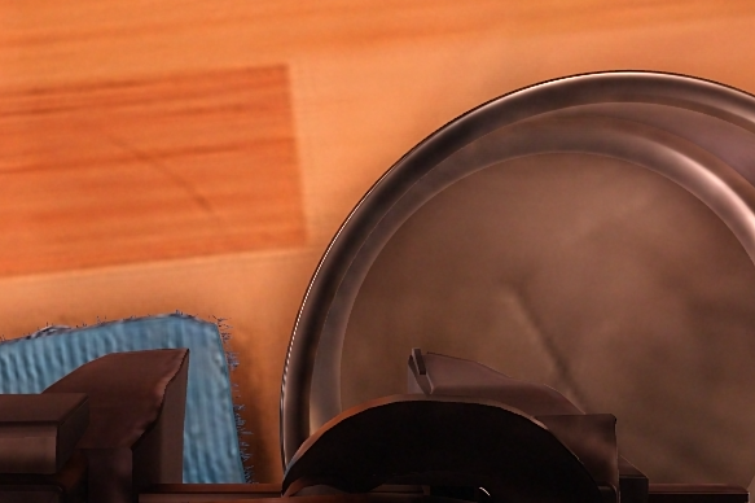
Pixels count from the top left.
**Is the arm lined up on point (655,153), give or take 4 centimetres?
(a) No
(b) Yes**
(a) No

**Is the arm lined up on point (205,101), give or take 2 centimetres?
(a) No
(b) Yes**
(a) No

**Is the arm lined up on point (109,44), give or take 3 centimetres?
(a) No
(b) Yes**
(a) No

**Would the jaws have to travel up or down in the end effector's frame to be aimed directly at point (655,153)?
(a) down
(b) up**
(b) up

